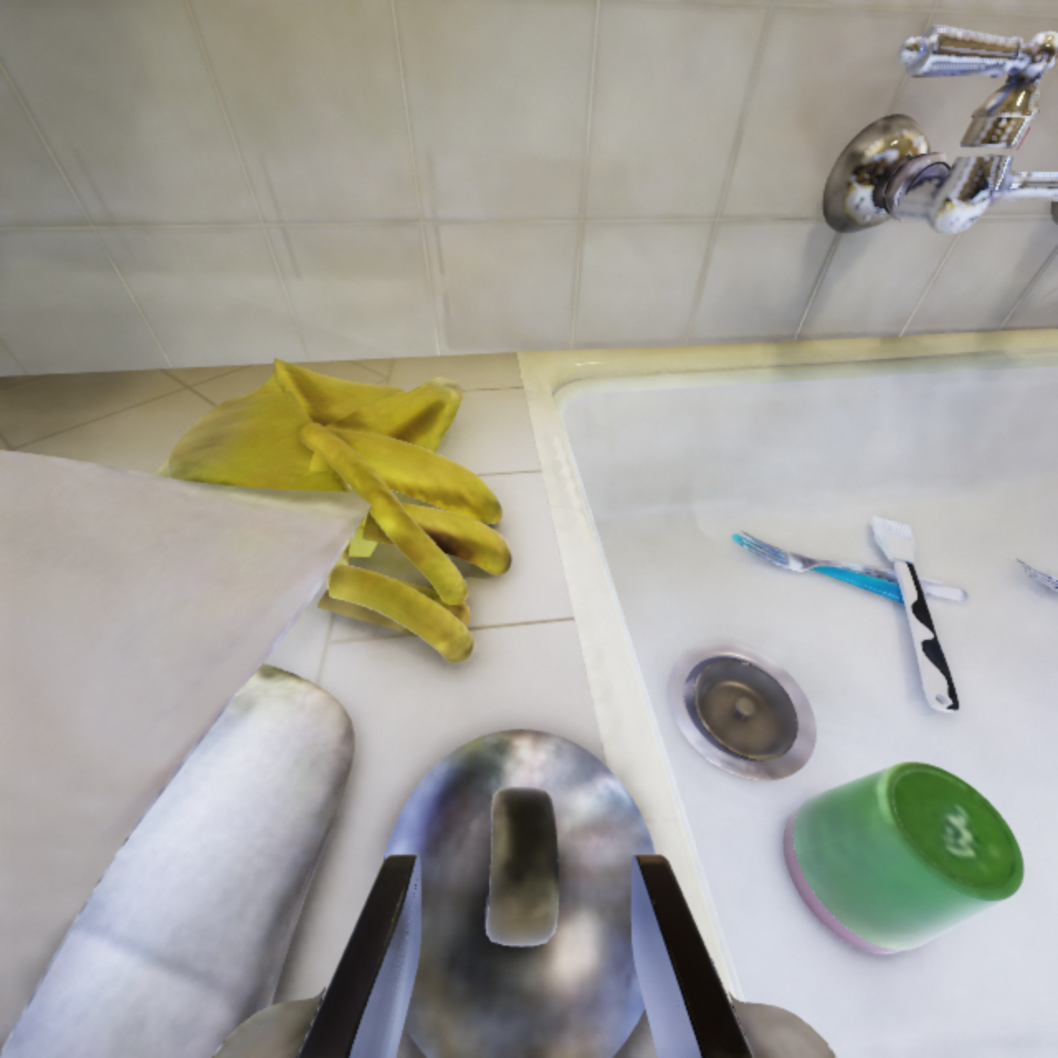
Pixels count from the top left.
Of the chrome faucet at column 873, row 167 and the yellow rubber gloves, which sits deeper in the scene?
the chrome faucet

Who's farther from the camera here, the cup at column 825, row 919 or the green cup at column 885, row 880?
the cup

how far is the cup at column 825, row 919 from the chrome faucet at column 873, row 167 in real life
0.493 metres

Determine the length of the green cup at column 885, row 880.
0.104 metres

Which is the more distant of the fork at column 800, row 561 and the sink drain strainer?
the fork

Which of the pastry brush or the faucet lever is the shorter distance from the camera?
the faucet lever

